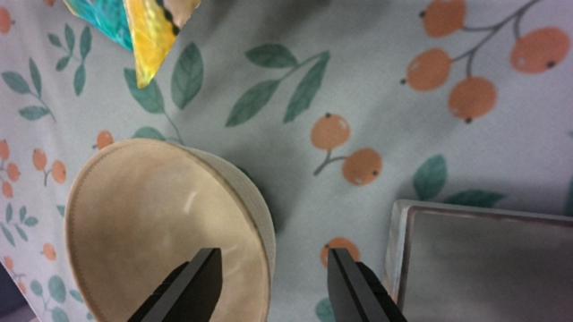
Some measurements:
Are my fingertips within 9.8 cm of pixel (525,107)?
No.
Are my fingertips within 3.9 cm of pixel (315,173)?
No.
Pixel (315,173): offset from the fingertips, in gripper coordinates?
Right by 2.4 cm / up by 3.3 cm / forward by 4.9 cm.
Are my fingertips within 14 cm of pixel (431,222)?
Yes.
